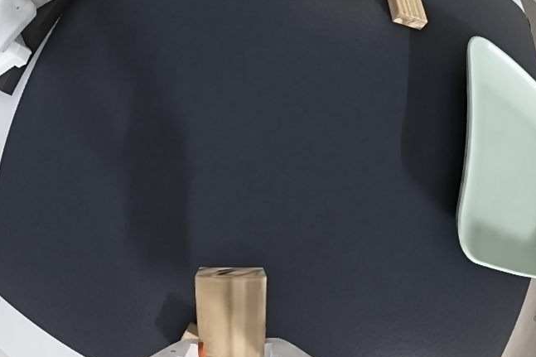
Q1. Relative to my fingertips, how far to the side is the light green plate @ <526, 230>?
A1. right by 19.4 centimetres

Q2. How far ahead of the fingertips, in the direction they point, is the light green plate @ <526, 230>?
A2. about 2.8 centimetres

